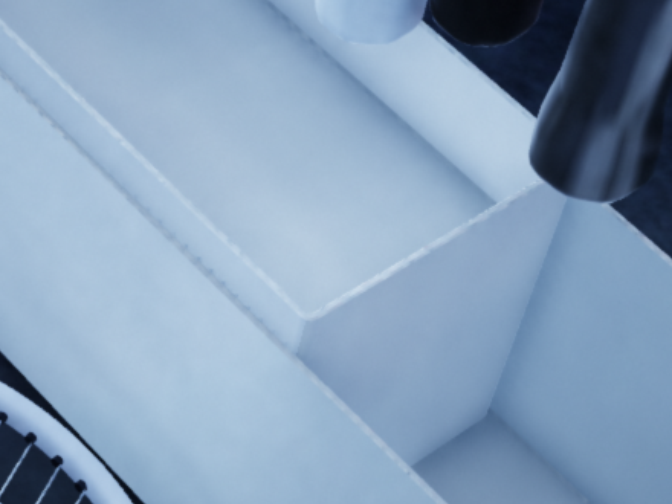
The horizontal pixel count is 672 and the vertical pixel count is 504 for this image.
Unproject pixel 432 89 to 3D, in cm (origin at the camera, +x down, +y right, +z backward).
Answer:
(-4.3, 2.6, -63.4)

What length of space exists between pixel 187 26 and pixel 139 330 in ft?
0.325

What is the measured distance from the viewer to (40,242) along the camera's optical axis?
2.042 feet

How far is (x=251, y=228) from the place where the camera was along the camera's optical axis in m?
0.614

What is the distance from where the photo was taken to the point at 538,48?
0.794 metres

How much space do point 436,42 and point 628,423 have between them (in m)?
0.114

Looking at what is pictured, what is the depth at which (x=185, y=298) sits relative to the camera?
581 mm

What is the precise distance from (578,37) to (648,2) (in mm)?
24

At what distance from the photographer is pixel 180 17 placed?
0.661m

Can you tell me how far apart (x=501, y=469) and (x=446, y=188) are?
8.6cm

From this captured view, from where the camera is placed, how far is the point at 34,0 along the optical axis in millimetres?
655

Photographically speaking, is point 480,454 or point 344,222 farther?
point 480,454

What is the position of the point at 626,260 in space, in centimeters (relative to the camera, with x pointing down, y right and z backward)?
(0.2, 7.4, -61.2)

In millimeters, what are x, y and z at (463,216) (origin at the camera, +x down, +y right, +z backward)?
(-9, 33, -631)

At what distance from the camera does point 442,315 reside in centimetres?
60.6

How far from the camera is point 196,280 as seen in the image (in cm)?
57.4

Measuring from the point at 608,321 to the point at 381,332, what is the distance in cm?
7.4

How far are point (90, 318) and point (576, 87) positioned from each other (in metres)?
0.164

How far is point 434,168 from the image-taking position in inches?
25.21
